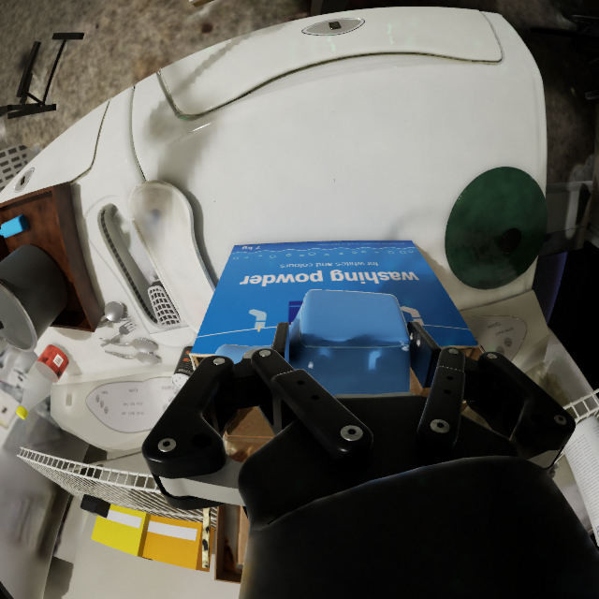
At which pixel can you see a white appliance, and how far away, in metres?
(316, 41), 0.307 metres

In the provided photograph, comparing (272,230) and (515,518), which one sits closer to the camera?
(515,518)

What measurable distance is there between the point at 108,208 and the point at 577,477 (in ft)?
2.960

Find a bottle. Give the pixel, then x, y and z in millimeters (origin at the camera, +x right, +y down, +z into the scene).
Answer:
(49, 376), at (-642, 198, 544)

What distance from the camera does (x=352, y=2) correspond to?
2.652 ft

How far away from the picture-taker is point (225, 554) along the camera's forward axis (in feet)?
0.828

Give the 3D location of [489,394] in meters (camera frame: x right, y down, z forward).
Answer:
(0.087, 0.044, 0.110)

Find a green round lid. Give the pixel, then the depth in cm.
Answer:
[517,215], 39.0 cm

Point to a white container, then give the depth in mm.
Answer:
(187, 283), 490 mm

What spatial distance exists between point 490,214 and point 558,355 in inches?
28.58

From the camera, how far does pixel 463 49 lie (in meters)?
0.275

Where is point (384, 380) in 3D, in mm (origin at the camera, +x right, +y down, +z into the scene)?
(46, 44, 153)

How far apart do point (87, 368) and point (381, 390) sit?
83.5cm

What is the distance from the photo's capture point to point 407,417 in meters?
0.083

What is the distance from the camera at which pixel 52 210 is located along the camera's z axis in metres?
0.397

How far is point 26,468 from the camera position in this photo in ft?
1.566

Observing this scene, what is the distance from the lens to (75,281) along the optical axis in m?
0.438

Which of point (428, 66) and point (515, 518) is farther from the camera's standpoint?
point (428, 66)

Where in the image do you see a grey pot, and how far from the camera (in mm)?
[38, 281], 408 mm

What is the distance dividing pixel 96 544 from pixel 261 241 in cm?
109.3

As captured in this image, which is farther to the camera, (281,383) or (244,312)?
(244,312)

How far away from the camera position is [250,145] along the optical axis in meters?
0.368
